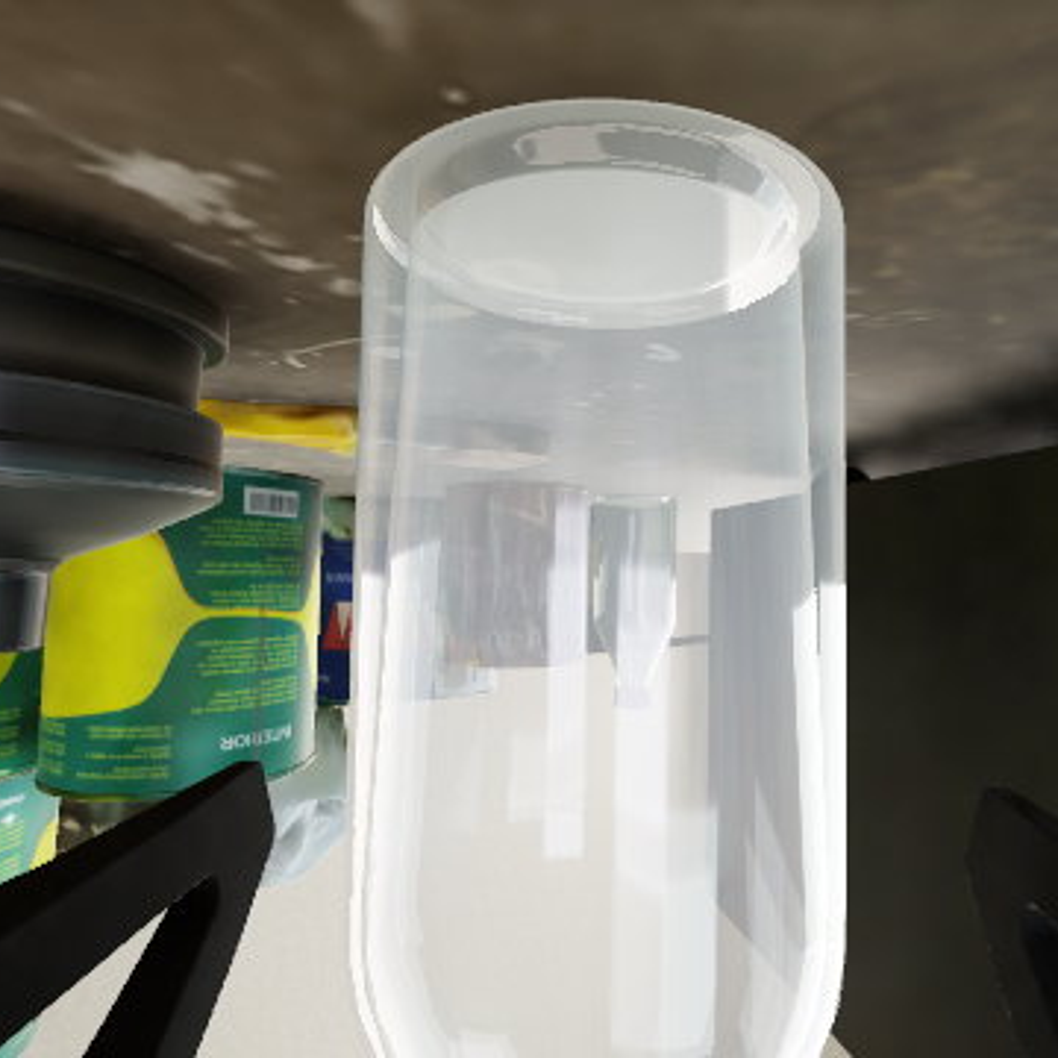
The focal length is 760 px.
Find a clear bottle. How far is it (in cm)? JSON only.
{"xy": [562, 906], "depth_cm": 7.6}
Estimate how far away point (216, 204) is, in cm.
13.0
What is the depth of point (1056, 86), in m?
0.095
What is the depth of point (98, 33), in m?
0.088
